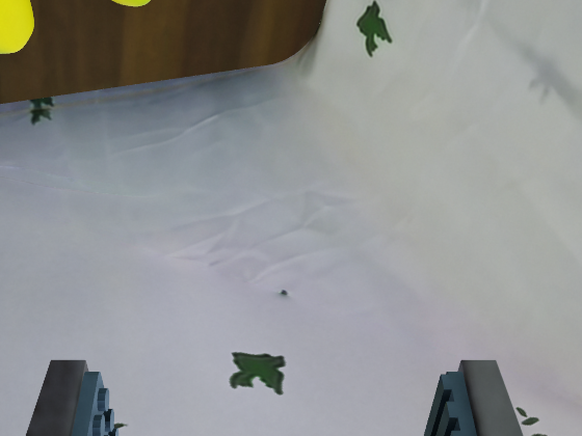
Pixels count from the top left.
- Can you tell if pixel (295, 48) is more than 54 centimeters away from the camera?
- Yes
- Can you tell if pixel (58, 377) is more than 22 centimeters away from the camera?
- No
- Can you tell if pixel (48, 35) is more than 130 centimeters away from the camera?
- No
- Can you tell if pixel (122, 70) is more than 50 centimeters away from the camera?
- Yes
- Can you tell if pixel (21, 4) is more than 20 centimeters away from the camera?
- Yes
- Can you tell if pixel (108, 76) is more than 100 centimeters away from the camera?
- No
